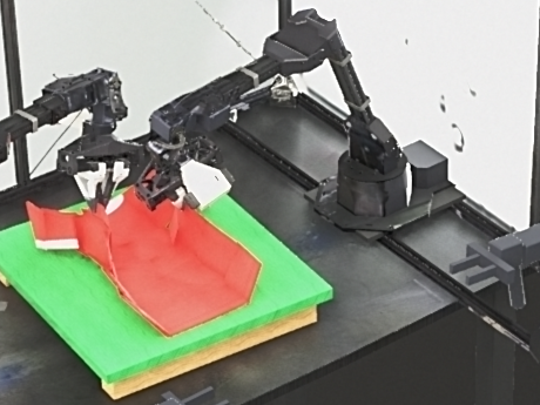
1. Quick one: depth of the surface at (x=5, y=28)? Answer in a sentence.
From the lens, the surface at (x=5, y=28) is about 4.69 metres away.
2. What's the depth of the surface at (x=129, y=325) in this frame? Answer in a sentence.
By my estimate, the surface at (x=129, y=325) is 4.42 metres from the camera.
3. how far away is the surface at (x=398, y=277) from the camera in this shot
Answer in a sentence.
In camera coordinates, the surface at (x=398, y=277) has a depth of 4.64 metres.
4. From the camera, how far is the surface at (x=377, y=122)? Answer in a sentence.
The estimated depth of the surface at (x=377, y=122) from the camera is 4.67 metres.
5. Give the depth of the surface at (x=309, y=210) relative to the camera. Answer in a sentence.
Relative to the camera, the surface at (x=309, y=210) sits at a depth of 4.82 metres.
